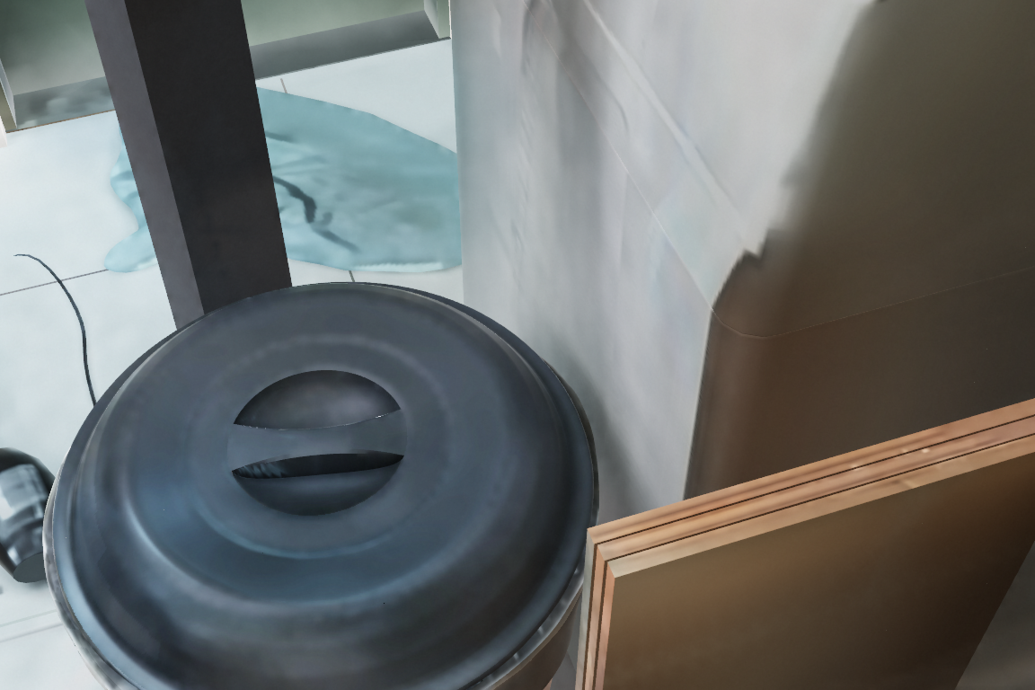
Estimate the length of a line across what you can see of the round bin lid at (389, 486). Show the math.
Real size ~ 45.2 cm
Opposite edges: (57, 486), (593, 486)
Size in pixels = 593 - 57 = 536 px
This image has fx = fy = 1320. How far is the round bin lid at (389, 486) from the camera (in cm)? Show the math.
Depth = focal length * real size / size in pixels = 1320 * 45.2 / 536 = 111.3 cm
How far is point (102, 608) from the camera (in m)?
1.03
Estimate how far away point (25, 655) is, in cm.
161.4
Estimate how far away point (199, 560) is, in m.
1.00
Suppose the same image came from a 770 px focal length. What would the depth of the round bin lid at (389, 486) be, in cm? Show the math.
Depth = focal length * real size / size in pixels = 770 * 45.2 / 536 = 64.9 cm
